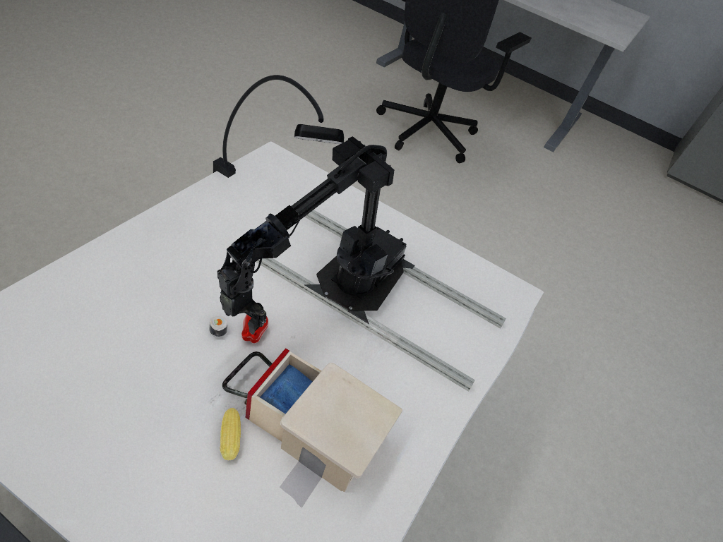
I'd like the distance from the camera to the wooden drawer cabinet at [351, 421]. Report lengths in centimeters. Use a full sentence.
The wooden drawer cabinet at [351, 421] is at a depth of 87 centimetres.
How far does the corn at [232, 424] lie from the point of view of this shot? Report lengths in centimeters. Use a full sentence.
The corn at [232, 424] sits 90 centimetres from the camera.
dist the corn at [232, 424] to the wooden drawer cabinet at [351, 421]? Report lengths in centimeters. Use a full sentence.
The 3D distance between the corn at [232, 424] and the wooden drawer cabinet at [351, 421] comes to 21 centimetres.
Looking at this photo, what's the depth of the spot at [547, 378]? Report lengths in centimeters. Use a full sentence.
The estimated depth of the spot at [547, 378] from the camera is 208 centimetres.
